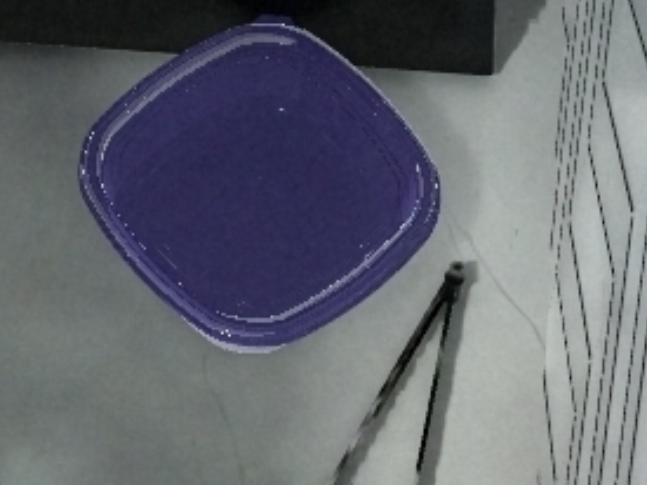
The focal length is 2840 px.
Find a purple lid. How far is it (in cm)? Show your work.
Pixel: (292, 128)
Endpoints: (160, 68), (357, 305)
Span in pixels = √((357 - 160)² + (305 - 68)²) = 308 px
Physical span ≈ 17.9 cm
Depth = focal length · physical span / span in pixels = 2840 · 17.9 / 308 = 165.1 cm
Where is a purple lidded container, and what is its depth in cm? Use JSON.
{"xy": [250, 38], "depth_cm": 161.1}
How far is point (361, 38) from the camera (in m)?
1.643
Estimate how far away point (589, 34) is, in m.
1.498
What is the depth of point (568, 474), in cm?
137.0
